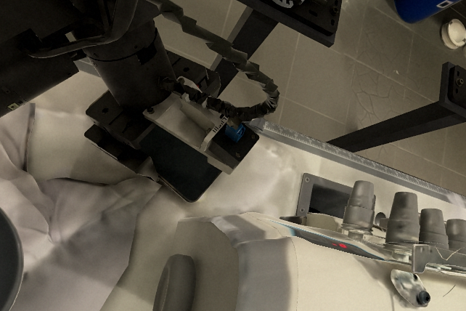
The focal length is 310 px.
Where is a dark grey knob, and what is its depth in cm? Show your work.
Pixel: (400, 221)
Edge pixels: (401, 245), (407, 191)
Size in the image = sqrt((407 - 401)^2 + (245 - 191)^2) = 54 px
True size: about 4.2 cm
Distance = focal length * true size / size in the image = 310 * 4.2 / 54 = 24.1 cm
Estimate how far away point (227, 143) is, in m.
0.247
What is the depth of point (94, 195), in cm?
32.4
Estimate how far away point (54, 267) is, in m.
0.277
